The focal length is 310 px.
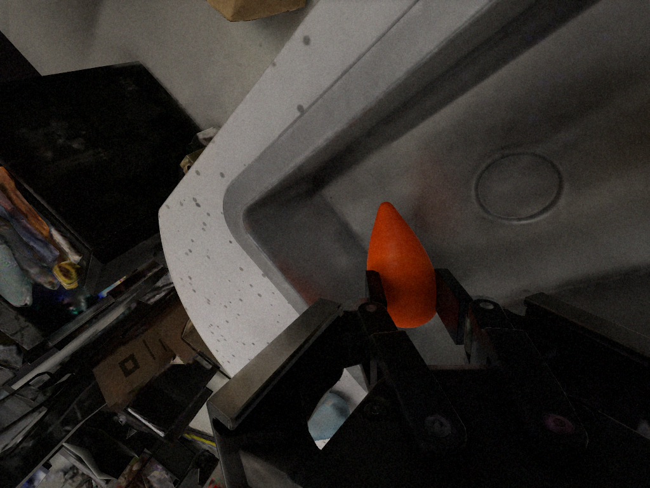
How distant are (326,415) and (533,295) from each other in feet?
0.529

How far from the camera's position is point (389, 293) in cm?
15.7

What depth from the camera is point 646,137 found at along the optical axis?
0.131 m

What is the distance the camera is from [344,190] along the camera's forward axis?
211 mm

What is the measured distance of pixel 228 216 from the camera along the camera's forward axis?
0.175 meters

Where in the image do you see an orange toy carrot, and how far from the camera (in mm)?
(405, 293), 154 mm

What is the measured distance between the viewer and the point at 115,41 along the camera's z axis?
2.861ft

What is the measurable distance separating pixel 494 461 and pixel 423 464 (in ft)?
0.050

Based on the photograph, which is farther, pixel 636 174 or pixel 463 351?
pixel 463 351

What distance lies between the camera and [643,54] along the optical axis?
11.8cm

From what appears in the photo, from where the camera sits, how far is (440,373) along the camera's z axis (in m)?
0.090

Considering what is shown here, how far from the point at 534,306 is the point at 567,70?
0.101m

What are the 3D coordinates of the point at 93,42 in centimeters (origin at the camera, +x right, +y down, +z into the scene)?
(-68.3, -59.3, 91.0)

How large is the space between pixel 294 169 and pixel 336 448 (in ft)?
0.344

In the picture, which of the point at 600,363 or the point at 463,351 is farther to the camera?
the point at 463,351

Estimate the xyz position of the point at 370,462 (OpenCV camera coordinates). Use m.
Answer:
(0.010, 0.047, 0.066)

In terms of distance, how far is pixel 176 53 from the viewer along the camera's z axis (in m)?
0.804

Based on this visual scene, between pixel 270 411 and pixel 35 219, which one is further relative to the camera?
pixel 35 219
